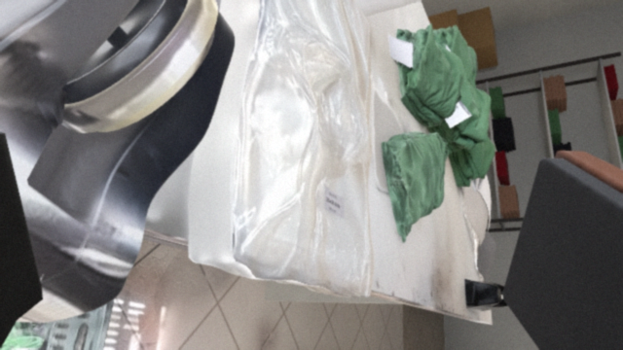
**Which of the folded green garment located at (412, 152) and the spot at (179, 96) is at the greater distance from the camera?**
My answer is the folded green garment located at (412, 152).

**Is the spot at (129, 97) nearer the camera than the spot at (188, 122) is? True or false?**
True

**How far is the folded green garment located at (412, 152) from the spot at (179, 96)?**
Straight line: 22.6in.

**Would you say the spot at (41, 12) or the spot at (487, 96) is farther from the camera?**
That would be the spot at (487, 96).

